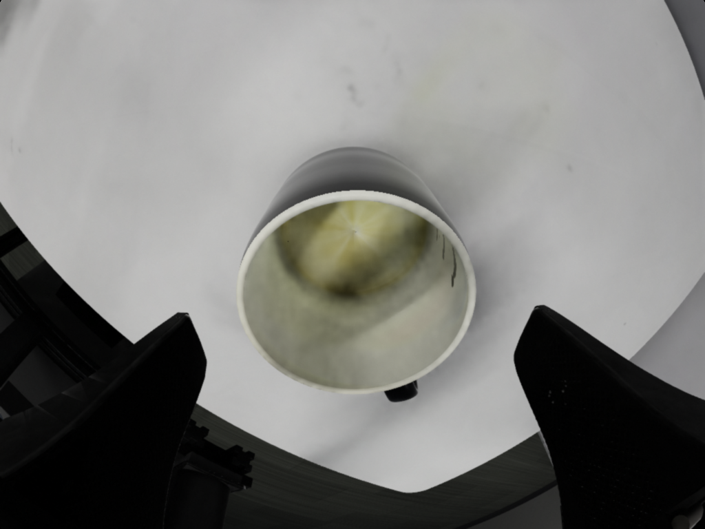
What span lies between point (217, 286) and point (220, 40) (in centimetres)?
16.1

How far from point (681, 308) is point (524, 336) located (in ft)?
1.36

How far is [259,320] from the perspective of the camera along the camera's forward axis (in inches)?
4.53

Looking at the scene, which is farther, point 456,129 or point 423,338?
point 456,129

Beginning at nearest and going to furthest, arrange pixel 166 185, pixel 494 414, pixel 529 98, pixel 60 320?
pixel 529 98 < pixel 166 185 < pixel 494 414 < pixel 60 320

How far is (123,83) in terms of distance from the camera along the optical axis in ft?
0.44

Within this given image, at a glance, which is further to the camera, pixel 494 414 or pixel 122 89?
pixel 494 414

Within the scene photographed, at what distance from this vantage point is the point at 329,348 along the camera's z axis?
14.0 centimetres

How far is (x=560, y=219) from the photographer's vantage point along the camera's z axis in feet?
0.59

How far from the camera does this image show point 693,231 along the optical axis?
178mm

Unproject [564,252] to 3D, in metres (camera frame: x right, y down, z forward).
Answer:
(0.160, -0.009, 0.190)

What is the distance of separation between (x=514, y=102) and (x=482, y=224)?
0.264 ft

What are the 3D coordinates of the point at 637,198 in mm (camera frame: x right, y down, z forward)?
(237, -55, 168)

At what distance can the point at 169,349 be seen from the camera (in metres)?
0.07

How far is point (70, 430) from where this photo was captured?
0.03 m

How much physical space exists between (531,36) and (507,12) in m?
0.02

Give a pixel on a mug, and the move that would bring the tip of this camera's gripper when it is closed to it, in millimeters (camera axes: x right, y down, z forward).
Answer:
(320, 266), offset (-21, -21, 101)

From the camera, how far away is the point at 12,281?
0.800ft
